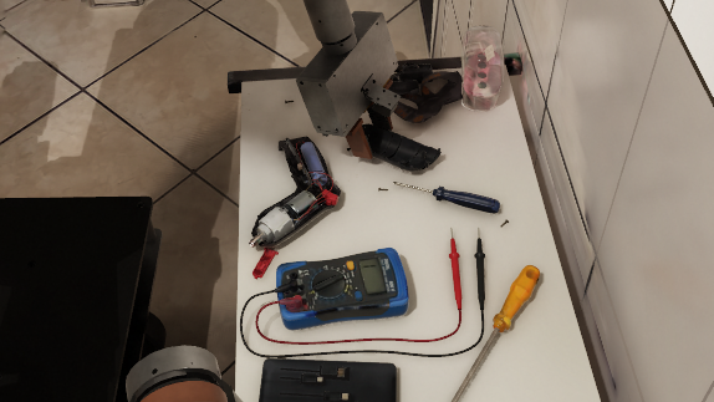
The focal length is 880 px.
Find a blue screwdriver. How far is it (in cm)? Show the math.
Position in the image: (480, 202)
Edges: (393, 181), (499, 207)
Size in pixels = √((499 − 393)² + (207 − 181)²) = 109 px
Real size ≈ 13.7 cm
Depth = focal length × real size ÷ size in pixels = 880 × 13.7 ÷ 109 = 110.6 cm
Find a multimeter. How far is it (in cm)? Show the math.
Position in the image: (352, 280)
Edges: (337, 259), (346, 320)
Size in pixels = √((346 − 337)² + (320 − 259)²) = 62 px
Real size ≈ 7.2 cm
Depth = focal length × real size ÷ size in pixels = 880 × 7.2 ÷ 62 = 102.2 cm
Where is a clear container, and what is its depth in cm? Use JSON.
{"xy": [474, 102], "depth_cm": 119.3}
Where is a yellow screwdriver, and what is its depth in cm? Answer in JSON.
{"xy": [524, 291], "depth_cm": 98.0}
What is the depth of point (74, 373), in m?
1.264
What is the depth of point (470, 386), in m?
0.929
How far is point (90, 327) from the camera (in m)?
1.315
